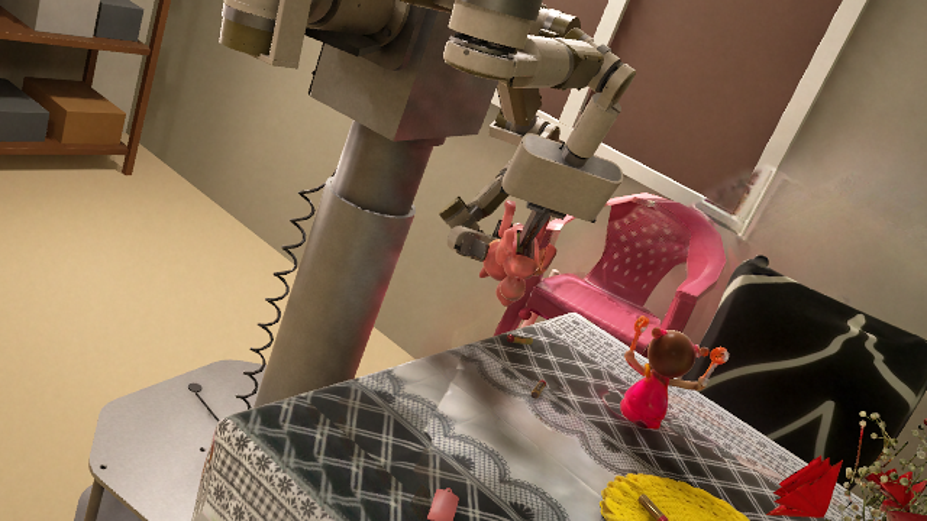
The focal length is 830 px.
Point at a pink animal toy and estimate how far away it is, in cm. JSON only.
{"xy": [520, 267], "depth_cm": 125.2}
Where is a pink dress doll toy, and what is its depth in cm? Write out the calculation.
Location: (652, 397)
Edge pixels: (646, 428), (684, 334)
Size in the image = √((684 - 646)² + (428 - 334)²) = 101 px
True size ≈ 17.0 cm
Depth = focal length × true size / size in the image = 830 × 17.0 / 101 = 139.7 cm
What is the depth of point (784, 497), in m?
1.01
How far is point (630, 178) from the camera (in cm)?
233.4
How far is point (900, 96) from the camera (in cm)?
191.7
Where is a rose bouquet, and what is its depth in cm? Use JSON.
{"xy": [895, 494], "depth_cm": 98.8}
